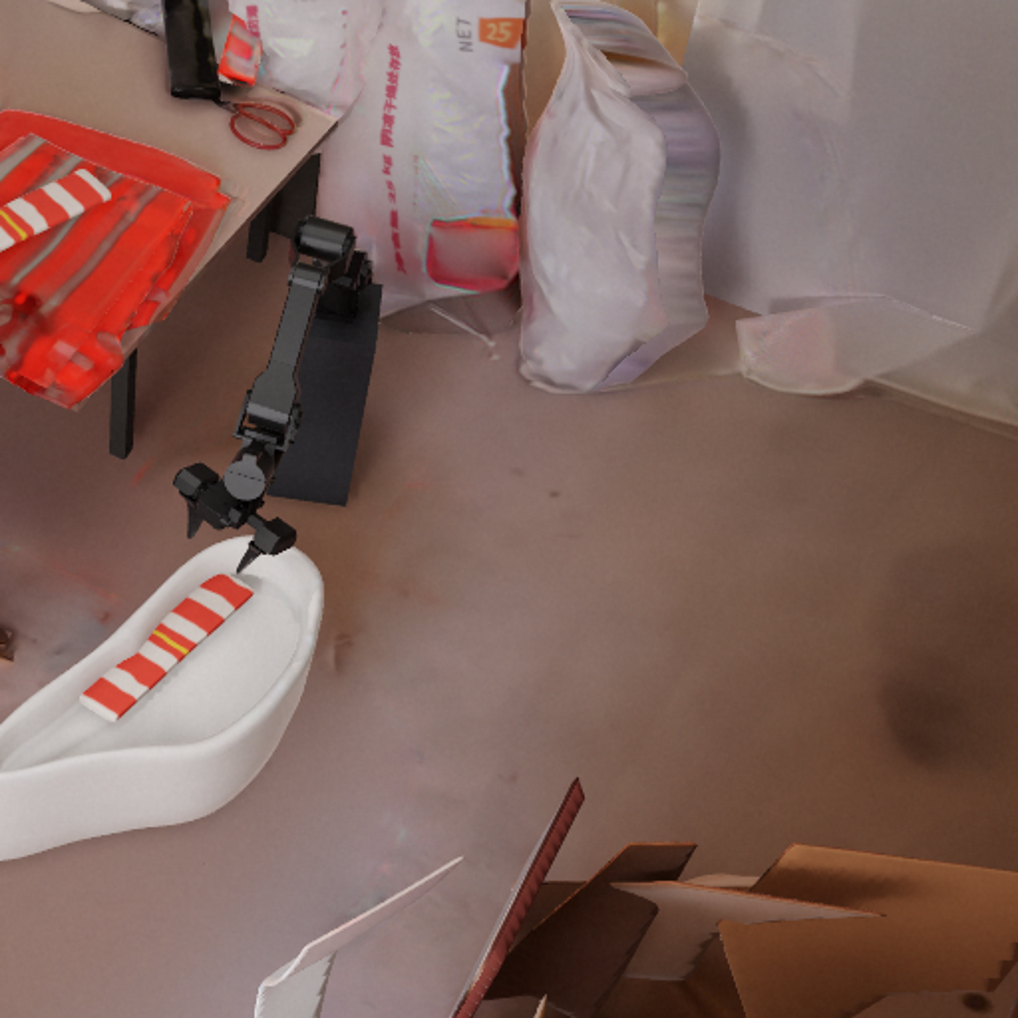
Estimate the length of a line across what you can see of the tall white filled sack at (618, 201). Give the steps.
Real size ≈ 69.7 cm
Edge pixels: (604, 387), (633, 14)
Size in the image = sqrt((633 - 604)^2 + (387 - 14)^2) = 374 px
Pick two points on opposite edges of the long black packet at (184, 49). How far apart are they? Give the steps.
Real size ≈ 8.5 cm
Edge pixels: (167, 52), (214, 46)
Size in the image = sqrt((214 - 167)^2 + (52 - 46)^2) = 47 px
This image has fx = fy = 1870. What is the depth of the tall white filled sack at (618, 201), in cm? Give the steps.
Distance = focal length * real size / size in the image = 1870 * 69.7 / 374 = 348.5 cm
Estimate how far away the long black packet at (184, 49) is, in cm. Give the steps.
Distance = focal length * real size / size in the image = 1870 * 8.5 / 47 = 338.2 cm
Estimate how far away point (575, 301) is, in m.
3.443
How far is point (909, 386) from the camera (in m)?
3.634
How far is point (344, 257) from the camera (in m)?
2.586
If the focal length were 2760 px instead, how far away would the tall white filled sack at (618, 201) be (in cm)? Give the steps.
Distance = focal length * real size / size in the image = 2760 * 69.7 / 374 = 514.4 cm
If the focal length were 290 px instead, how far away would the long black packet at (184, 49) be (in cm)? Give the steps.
Distance = focal length * real size / size in the image = 290 * 8.5 / 47 = 52.4 cm
